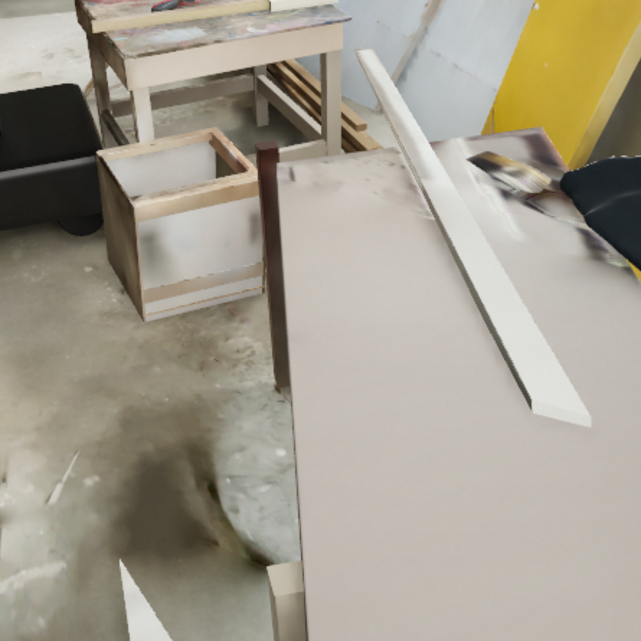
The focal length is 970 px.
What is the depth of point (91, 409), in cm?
205.6
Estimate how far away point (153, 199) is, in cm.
212.5
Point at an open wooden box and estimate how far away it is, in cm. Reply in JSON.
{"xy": [199, 239], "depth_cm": 221.3}
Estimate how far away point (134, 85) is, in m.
2.35
